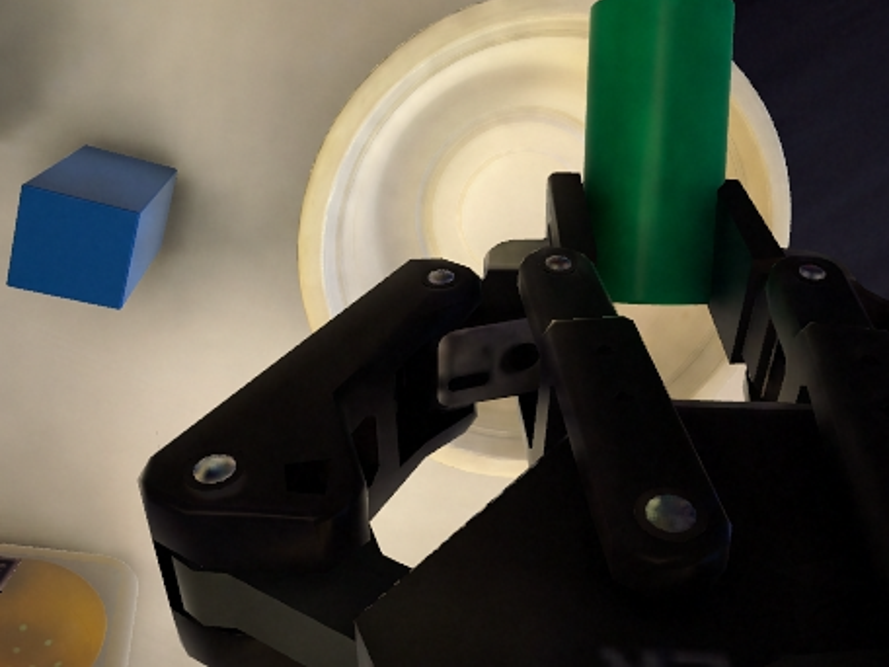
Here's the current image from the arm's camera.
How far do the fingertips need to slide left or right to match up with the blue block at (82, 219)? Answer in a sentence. With respect to the gripper tips, the lateral displacement of the blue block at (82, 219) is 14.2 cm left.
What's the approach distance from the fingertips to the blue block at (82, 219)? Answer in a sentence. Measured along the approach axis, the fingertips are short of the blue block at (82, 219) by 3.9 cm.
